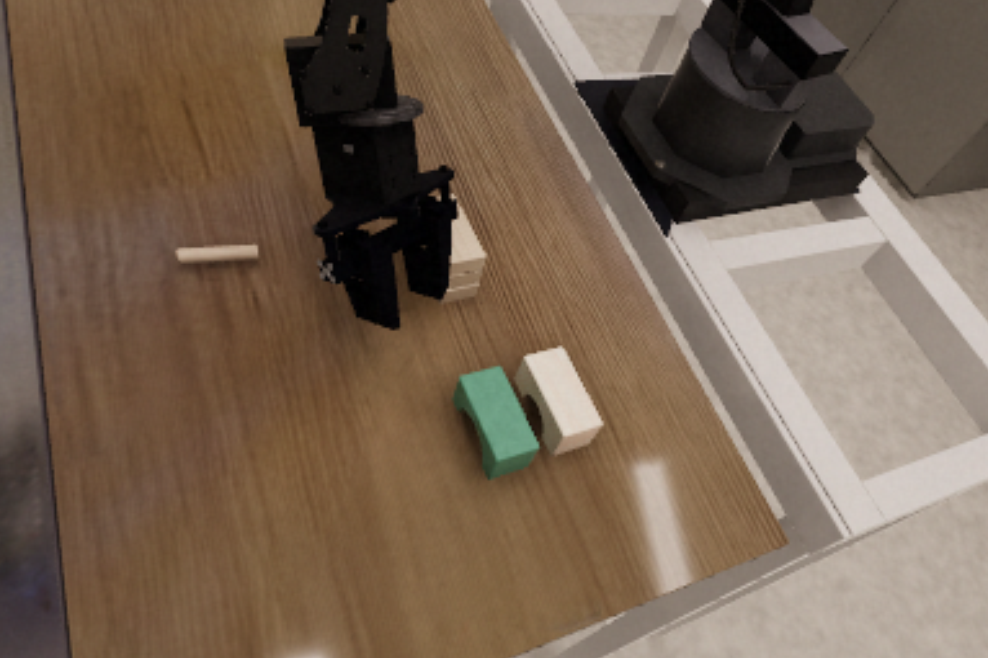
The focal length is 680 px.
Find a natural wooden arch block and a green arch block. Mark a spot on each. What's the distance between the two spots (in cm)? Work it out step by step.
Natural wooden arch block: pixel (558, 396), depth: about 41.9 cm
Green arch block: pixel (501, 450), depth: about 39.0 cm
Offset across the image: about 4.5 cm
Depth offset = 41.9 - 39.0 = 2.9 cm
Total distance = sqrt(offset across the image^2 + depth offset^2) = sqrt(4.5^2 + 2.9^2) = 5.4 cm
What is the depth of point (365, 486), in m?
0.39
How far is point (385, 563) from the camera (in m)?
0.37
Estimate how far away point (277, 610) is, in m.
0.34
